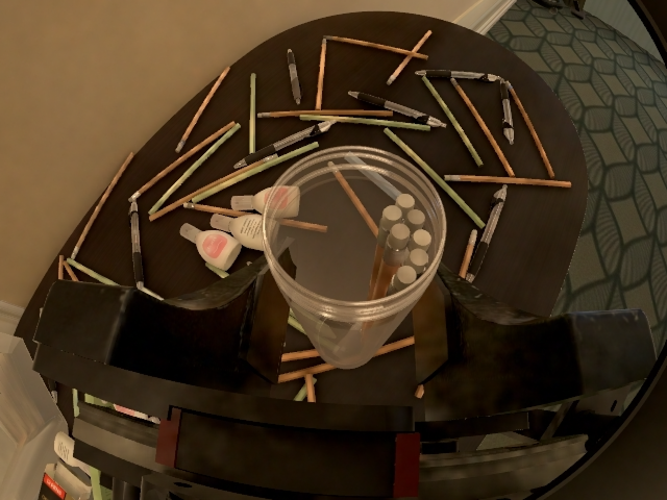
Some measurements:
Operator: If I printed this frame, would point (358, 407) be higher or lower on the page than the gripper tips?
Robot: lower
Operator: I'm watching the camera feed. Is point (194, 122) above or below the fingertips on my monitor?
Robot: above
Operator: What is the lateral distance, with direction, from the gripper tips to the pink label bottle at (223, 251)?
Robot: left: 131 mm
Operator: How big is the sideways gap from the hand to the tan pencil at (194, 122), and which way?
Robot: left: 236 mm
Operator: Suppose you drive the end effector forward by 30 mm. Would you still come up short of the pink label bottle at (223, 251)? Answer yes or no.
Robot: yes
